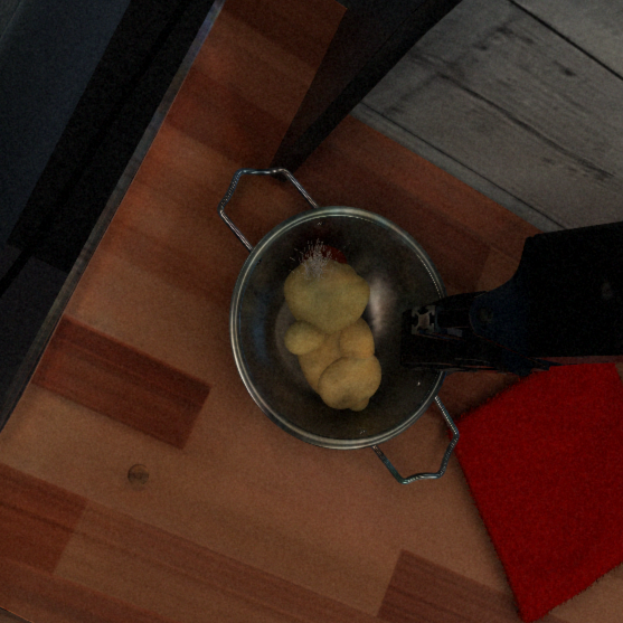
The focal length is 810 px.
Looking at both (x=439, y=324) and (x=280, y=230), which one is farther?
(x=280, y=230)

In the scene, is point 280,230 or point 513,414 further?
point 513,414

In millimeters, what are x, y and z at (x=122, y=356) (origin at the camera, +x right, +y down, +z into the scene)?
(-74, 17, 316)

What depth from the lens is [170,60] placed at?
880 mm

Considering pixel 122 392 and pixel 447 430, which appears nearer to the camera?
pixel 122 392

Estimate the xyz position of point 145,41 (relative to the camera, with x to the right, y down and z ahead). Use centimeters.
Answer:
(-17.8, -29.0, 87.3)

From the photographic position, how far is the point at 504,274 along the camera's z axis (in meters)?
0.384

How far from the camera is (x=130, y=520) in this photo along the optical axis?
12.23 inches

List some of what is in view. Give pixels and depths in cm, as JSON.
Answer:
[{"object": "cloth", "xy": [543, 452], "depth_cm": 37.5}]

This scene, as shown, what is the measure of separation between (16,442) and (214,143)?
0.142m

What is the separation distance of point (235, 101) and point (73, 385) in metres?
0.136

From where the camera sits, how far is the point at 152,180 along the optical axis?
1.076ft

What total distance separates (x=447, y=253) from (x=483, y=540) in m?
0.132

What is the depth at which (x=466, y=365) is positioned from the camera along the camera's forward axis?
0.996 ft

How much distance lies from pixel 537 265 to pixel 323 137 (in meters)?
0.092

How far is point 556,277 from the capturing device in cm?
28.6

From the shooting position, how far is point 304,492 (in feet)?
1.105

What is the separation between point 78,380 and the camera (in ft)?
1.015
